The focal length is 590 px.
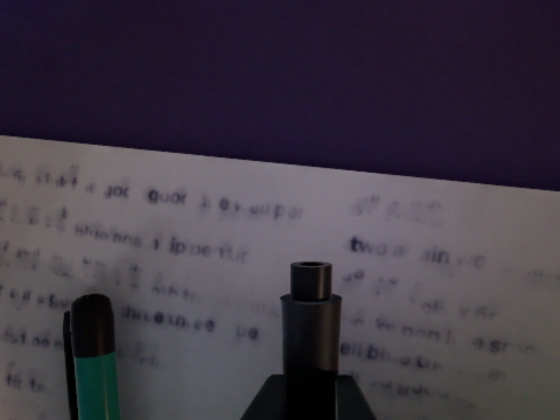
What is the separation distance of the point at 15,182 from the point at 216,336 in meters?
0.079

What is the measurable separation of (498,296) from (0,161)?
0.500 feet

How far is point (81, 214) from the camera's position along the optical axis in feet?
0.594

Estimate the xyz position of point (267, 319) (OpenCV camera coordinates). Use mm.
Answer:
(-3, 30, 165)

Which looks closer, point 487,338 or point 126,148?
point 487,338

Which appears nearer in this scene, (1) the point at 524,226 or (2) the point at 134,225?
(1) the point at 524,226

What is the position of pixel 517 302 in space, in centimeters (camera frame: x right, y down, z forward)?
(6.0, 2.4, 14.7)

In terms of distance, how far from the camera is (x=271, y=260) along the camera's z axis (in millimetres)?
165

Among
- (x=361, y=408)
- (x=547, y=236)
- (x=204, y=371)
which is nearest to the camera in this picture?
(x=361, y=408)

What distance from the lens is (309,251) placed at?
161 millimetres

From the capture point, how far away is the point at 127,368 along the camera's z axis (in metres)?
0.178

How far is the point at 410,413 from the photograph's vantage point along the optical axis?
0.507 feet

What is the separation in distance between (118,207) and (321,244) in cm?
6.2

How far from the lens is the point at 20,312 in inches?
7.39

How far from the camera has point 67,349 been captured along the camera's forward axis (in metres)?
0.176

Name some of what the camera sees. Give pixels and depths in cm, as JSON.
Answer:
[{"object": "green pen barrel", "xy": [98, 392], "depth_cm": 16.8}]

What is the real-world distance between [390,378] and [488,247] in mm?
43

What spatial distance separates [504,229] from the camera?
0.147 m
